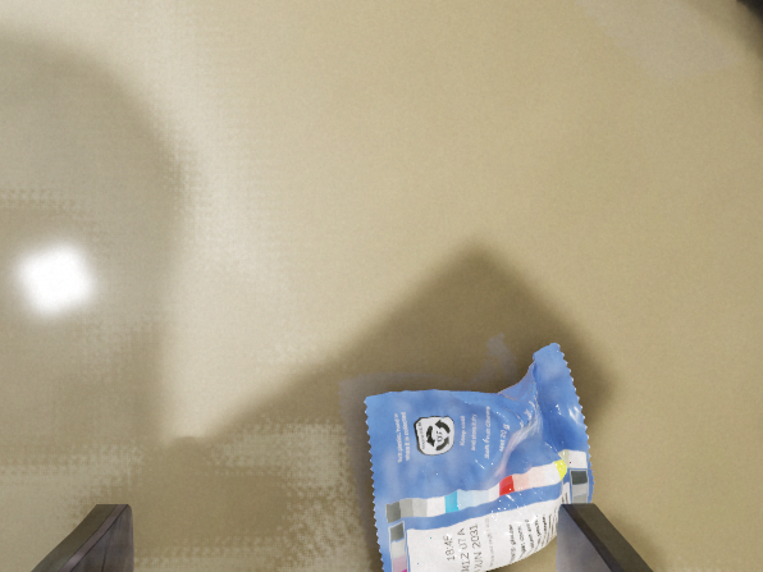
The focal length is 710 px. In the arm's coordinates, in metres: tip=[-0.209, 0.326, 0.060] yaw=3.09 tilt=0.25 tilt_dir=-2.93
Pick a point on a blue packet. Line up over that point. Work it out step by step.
Blue packet: at (433, 480)
Going straight down, the gripper lands at: (301, 454)
Gap right in the picture ≈ 0.037 m
Gap up in the picture ≈ -0.006 m
Picture right, in the arm's axes = (cos(yaw), sin(yaw)) = (cos(3.09), sin(3.09)) = (-0.999, 0.052)
Picture up, in the arm's axes = (-sin(yaw), cos(yaw)) = (-0.052, -0.999)
Move = gap right × picture right + gap up × picture up = 0.037 × (-0.999, 0.052) + (-0.006) × (-0.052, -0.999) = (-0.037, 0.008) m
Target = tip + move = (-0.209, 0.326) + (-0.037, 0.008) = (-0.246, 0.334) m
Distance to move = √((-0.037)² + 0.008²) = 0.038 m
Lined up before moving (within 0.02 m)? 0.038 ≥ 0.02, so no
